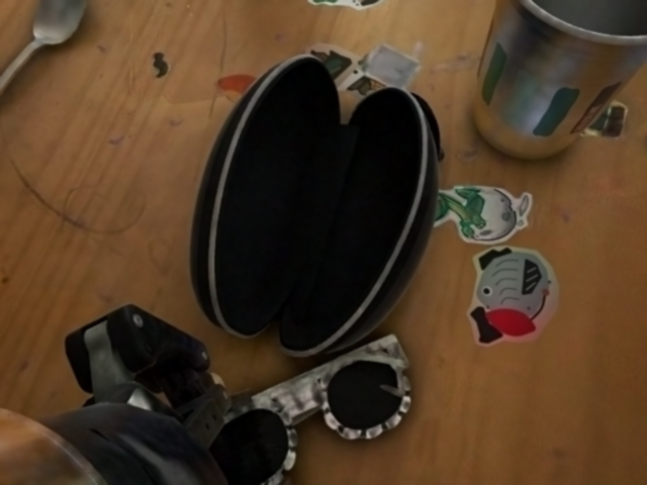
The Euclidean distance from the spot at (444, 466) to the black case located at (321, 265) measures 4.8 inches.
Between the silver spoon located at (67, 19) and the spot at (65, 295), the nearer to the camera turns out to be the spot at (65, 295).
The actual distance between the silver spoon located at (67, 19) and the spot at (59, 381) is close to 9.8 inches.
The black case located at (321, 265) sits 12.5 inches from the camera.
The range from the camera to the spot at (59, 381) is 12.0 inches.
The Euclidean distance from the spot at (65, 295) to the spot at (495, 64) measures 10.5 inches.
